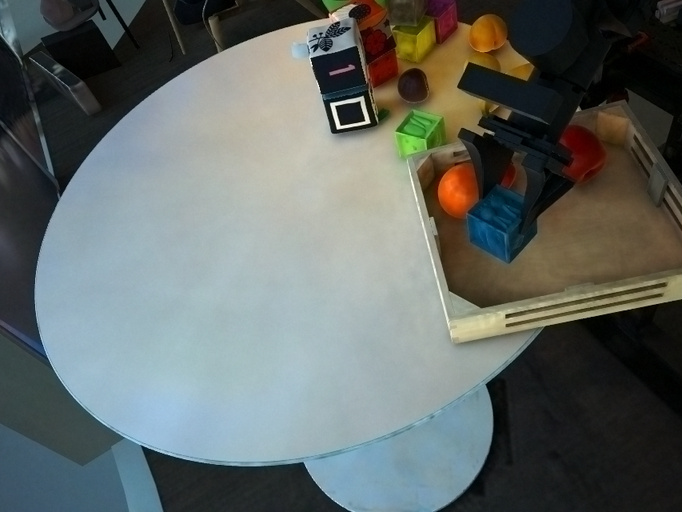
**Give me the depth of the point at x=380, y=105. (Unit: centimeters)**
The camera is 99.3 cm from the point at x=380, y=105.

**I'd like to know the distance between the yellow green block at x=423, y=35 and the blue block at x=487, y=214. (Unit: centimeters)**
50.8 cm

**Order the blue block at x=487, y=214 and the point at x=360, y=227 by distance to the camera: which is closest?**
It looks like the blue block at x=487, y=214 is nearer.

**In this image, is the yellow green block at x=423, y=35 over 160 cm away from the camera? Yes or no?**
No

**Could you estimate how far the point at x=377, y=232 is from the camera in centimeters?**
82.8 cm, roughly.

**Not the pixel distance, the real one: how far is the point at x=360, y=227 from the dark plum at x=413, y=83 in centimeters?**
Approximately 27.1 cm.

